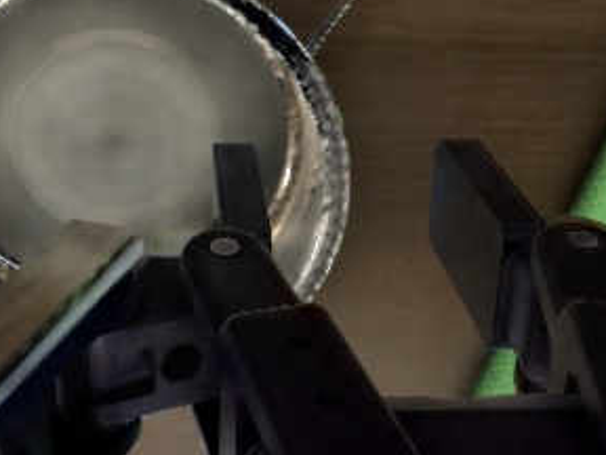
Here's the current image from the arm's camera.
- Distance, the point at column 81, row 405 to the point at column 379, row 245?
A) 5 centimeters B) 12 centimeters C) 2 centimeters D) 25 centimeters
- B
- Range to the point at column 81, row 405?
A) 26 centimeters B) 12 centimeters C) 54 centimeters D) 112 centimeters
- B
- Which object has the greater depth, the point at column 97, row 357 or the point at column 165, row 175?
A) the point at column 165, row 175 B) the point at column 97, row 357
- A
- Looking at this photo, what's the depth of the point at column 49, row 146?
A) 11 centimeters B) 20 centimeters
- B
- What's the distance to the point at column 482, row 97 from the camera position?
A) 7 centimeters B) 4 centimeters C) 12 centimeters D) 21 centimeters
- D
